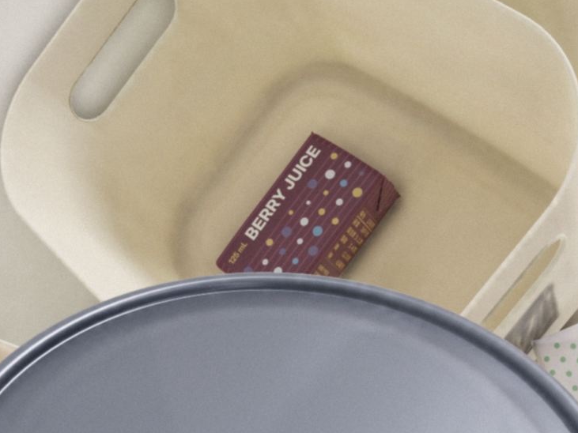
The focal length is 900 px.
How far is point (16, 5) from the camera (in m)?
0.413
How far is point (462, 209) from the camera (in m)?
0.451
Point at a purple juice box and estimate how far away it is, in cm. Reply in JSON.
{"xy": [330, 183], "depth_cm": 45.7}
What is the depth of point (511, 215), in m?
0.439
